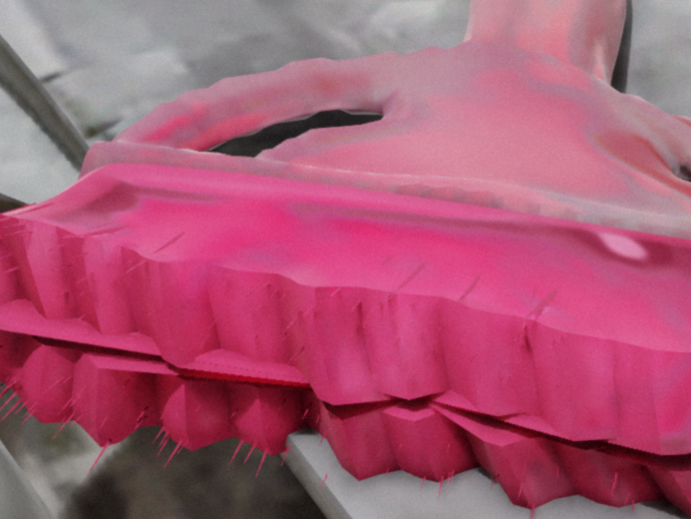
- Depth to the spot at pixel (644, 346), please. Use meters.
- 0.463 meters
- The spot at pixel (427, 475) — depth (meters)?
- 0.478 meters
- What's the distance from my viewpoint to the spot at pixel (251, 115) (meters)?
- 0.556 meters
